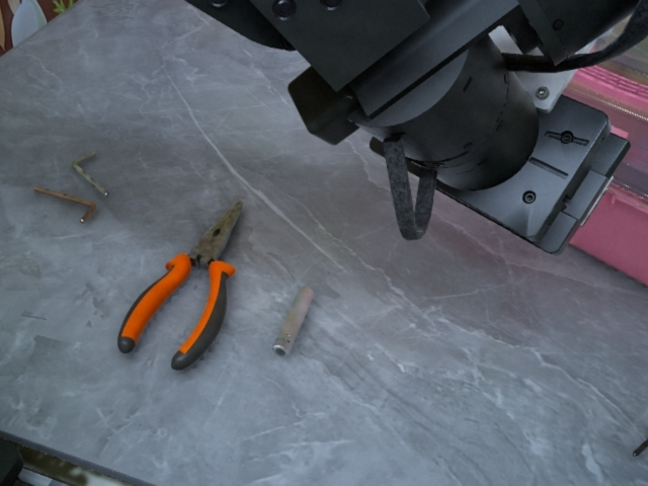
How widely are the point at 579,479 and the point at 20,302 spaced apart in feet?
1.287

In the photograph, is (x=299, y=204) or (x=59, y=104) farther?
(x=59, y=104)

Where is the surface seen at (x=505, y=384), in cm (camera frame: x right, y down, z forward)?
(11.8, 9.2, 42.4)

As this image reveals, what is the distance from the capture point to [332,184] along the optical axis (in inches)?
22.41

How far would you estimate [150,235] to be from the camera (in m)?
0.523

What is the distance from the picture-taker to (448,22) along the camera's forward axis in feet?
0.696

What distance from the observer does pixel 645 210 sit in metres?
0.440

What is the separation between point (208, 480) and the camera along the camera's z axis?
37.7cm

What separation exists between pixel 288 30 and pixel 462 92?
0.067 m

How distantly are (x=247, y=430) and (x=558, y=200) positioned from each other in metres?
0.229

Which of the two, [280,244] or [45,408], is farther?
[280,244]

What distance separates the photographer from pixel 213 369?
17.00 inches

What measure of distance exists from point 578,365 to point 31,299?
0.387 metres

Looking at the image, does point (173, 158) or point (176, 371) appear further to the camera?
point (173, 158)

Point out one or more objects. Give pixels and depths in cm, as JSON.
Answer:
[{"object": "metal cylinder", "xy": [301, 299], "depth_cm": 46.0}]

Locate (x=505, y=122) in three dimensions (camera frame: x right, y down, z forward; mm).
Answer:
(72, -48, 259)

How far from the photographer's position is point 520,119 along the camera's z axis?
0.896ft

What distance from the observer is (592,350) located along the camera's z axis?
44.3 cm
